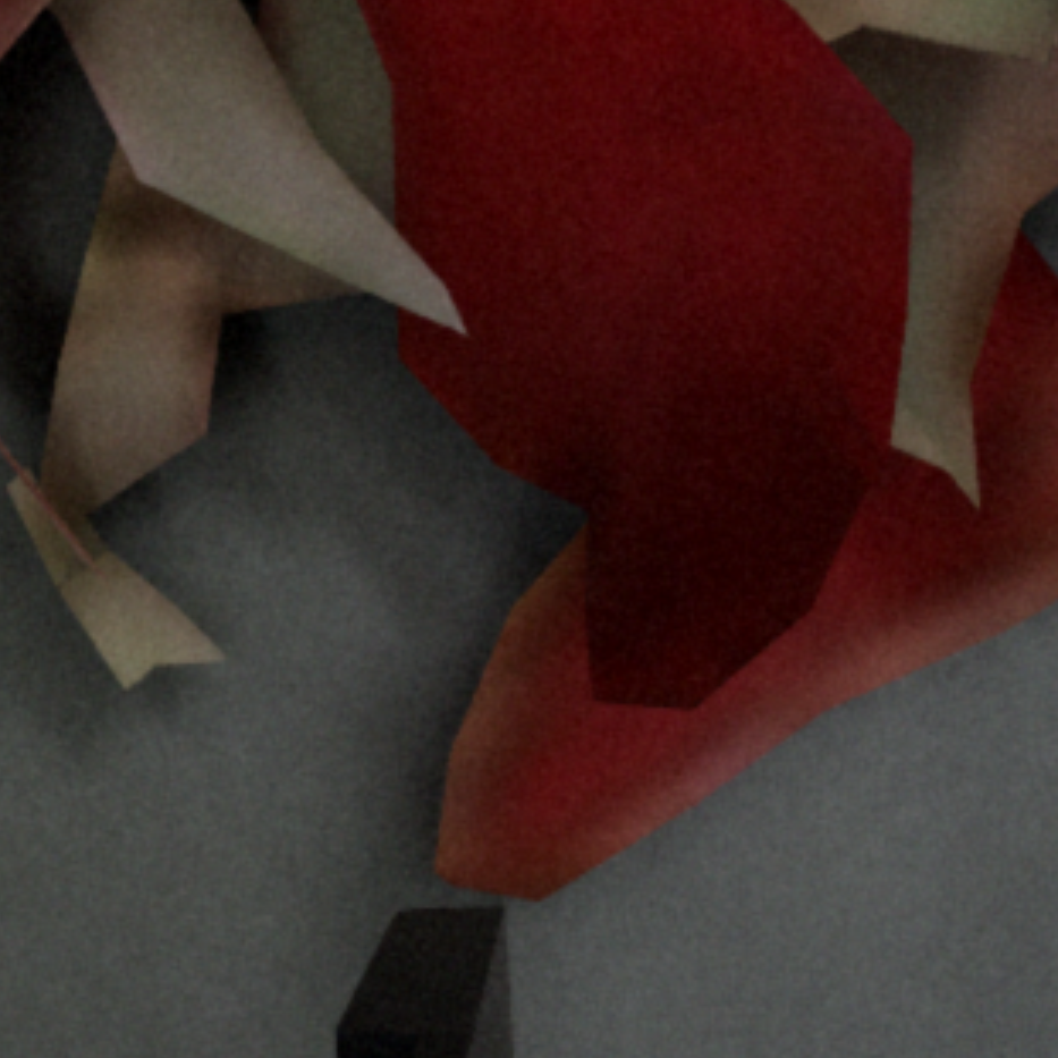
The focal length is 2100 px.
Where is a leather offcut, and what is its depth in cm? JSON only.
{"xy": [733, 386], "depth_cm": 15.3}
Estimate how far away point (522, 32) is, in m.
0.16
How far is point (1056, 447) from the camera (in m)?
0.18
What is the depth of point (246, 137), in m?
0.16
